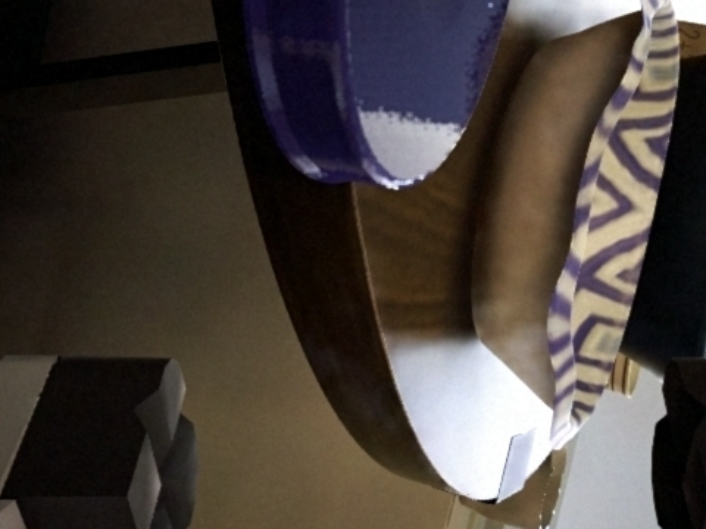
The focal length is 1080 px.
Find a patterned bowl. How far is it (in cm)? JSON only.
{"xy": [543, 190], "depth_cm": 28.8}
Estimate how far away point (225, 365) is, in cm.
126.8
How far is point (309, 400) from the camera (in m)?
1.235
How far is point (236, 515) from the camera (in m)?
1.239
